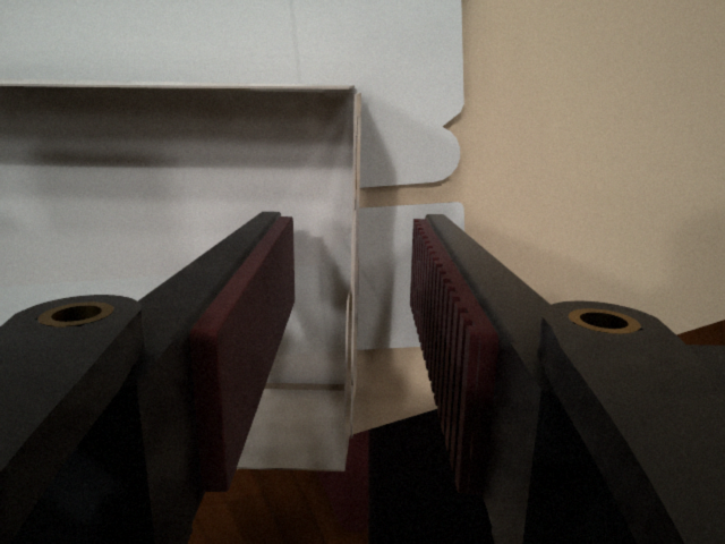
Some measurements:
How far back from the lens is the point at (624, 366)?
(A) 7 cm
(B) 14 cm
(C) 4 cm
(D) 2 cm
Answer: (C) 4 cm
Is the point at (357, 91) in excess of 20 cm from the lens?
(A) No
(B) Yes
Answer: (A) No
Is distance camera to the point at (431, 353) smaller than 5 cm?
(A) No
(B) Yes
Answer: (A) No
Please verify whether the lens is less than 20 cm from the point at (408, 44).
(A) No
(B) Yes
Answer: (B) Yes
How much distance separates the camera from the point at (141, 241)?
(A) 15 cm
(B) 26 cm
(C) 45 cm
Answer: (A) 15 cm
